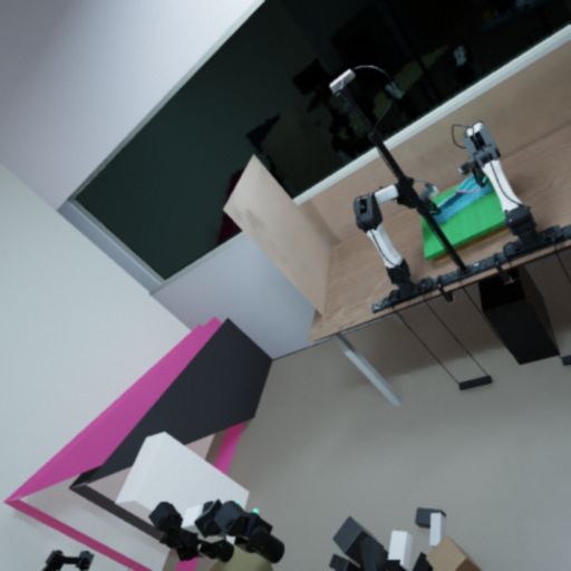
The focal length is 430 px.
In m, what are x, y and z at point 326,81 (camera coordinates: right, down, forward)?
(0.210, -1.048, 2.216)

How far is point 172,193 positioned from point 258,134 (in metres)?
0.789

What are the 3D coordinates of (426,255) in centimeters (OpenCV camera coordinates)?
(62.6, -13.1, 191.0)

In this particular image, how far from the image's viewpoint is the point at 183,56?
2.288 meters

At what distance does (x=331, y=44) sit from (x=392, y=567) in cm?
240.4

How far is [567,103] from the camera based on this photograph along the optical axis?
1947 millimetres

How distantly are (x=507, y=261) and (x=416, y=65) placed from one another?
1075 millimetres

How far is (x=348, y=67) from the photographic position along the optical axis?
7.039 ft

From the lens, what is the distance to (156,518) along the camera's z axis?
144.1cm

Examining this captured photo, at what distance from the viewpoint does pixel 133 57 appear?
7.724 ft

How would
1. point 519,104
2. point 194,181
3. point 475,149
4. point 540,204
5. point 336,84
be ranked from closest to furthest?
1. point 336,84
2. point 475,149
3. point 540,204
4. point 519,104
5. point 194,181

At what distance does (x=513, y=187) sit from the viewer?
1.963m

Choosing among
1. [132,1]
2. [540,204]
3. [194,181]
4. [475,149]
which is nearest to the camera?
[475,149]

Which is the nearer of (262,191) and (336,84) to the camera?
(336,84)

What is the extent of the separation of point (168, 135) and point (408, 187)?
1.689 meters

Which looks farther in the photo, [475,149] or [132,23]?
[132,23]

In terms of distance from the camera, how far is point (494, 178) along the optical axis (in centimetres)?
158.4

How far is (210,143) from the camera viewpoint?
2.607 meters

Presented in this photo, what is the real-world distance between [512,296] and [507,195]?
0.585 meters

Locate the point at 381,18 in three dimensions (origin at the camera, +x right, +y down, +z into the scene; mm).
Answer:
(443, -1226, 1976)

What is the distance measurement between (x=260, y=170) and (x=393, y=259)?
41.97 inches

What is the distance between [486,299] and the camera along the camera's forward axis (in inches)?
80.51

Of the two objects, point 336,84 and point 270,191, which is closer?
point 336,84
